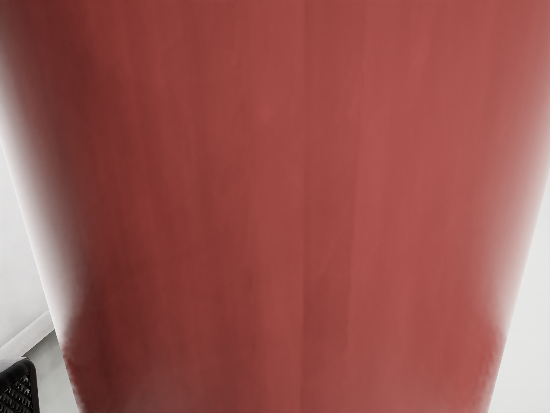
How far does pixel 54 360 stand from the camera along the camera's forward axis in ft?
0.65

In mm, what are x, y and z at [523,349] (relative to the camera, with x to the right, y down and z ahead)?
(79, 45, 199)

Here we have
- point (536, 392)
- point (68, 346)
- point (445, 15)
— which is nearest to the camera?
point (445, 15)

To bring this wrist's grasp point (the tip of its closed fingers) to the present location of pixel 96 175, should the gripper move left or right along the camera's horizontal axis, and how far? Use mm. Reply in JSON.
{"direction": "left", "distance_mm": 20}

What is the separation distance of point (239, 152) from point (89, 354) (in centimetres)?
3.7

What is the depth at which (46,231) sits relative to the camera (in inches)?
2.58

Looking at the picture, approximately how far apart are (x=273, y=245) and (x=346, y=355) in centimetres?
1.6

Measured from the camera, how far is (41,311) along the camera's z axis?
21.3 centimetres

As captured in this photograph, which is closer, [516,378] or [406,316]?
[406,316]

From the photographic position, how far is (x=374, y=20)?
0.04m

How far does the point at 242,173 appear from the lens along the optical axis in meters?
0.05

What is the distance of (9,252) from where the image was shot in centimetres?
24.1

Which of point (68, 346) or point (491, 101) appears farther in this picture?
point (68, 346)

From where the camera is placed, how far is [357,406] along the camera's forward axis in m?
0.07

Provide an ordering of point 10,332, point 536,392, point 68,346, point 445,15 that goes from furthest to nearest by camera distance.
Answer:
1. point 10,332
2. point 536,392
3. point 68,346
4. point 445,15

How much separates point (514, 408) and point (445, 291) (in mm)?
138

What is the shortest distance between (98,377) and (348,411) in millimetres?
30

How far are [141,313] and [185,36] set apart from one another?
0.097 feet

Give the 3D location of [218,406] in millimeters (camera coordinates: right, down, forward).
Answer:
(-6, 21, 66)

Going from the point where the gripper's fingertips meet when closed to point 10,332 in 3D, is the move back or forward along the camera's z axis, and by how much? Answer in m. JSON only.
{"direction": "forward", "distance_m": 0.084}

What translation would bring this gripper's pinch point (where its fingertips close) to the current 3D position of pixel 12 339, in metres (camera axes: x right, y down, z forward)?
(-0.083, 0.001, 0.065)

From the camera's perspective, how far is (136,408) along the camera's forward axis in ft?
0.24

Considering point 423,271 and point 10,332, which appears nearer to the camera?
point 423,271

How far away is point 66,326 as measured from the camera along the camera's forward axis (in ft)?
0.24

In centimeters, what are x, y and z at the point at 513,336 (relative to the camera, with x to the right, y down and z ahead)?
(7.7, 4.2, 20.3)

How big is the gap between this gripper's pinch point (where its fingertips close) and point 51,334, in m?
0.12
